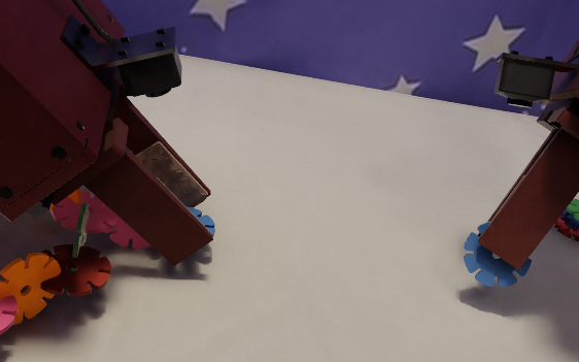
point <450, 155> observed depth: 54 centimetres.
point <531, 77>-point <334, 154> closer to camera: Point <531, 77>.
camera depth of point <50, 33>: 29 centimetres.
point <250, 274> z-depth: 37 centimetres.
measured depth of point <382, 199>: 46 centimetres.
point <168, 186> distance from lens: 37 centimetres.
